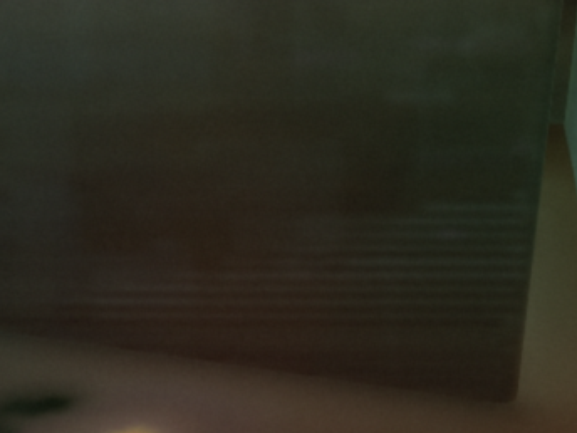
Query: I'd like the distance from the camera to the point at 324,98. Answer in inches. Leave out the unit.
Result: 8.9
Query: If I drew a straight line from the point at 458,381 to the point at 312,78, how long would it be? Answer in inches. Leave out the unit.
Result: 3.2
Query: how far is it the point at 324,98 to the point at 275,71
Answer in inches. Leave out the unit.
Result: 0.5
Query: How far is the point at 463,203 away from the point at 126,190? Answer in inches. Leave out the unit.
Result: 3.3
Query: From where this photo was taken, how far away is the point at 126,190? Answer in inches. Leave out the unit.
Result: 9.6
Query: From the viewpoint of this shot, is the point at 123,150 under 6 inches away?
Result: no
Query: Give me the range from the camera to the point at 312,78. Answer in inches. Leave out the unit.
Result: 8.9
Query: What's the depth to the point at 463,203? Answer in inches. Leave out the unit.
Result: 8.8
